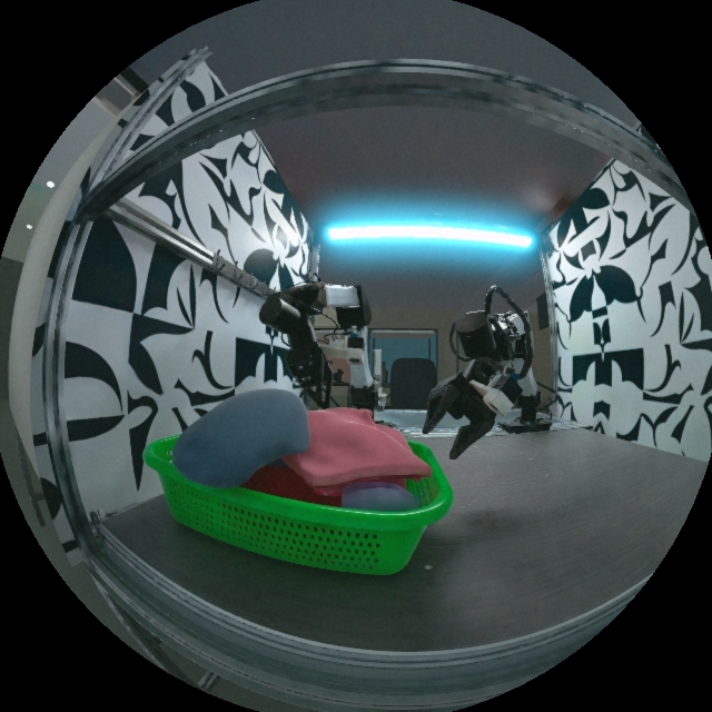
how far between the green basket near (393, 550) and the spot at (249, 594)
I need it in cm.

14.3 centimeters.

Along the viewing direction, how far away is the green basket near (393, 550) (cm)?

17.8 centimeters.

How far apart are the spot at (251, 435) and the spot at (254, 591) in real space, point to point (cm)?

15.9 centimeters.

does the camera sit more than 30 centimeters from the spot at (251, 435)

No.

ok so the spot at (541, 432) and the spot at (249, 594), which one is further away from the camera in this shot

The spot at (541, 432).

Please compare the spot at (254, 591) and the spot at (407, 225) and say which is nearer to the camera.

The spot at (254, 591).

Can you tell me whether the spot at (405, 595) or the spot at (265, 484) is closer to the camera?

The spot at (405, 595).

